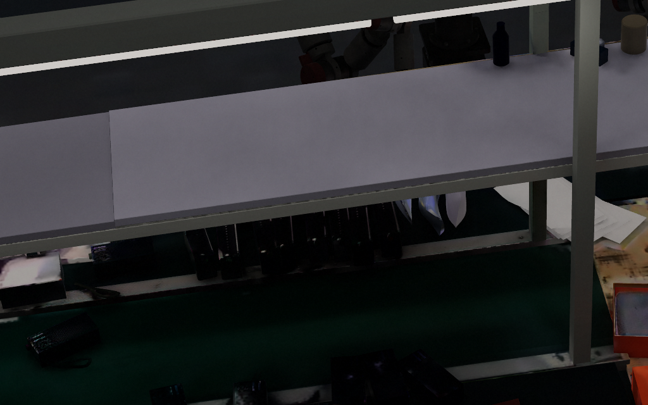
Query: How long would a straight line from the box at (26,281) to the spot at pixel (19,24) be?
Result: 4.1 ft
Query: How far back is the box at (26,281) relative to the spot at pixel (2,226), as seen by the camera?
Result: 2.0 ft
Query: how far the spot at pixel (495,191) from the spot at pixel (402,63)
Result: 1.3 ft
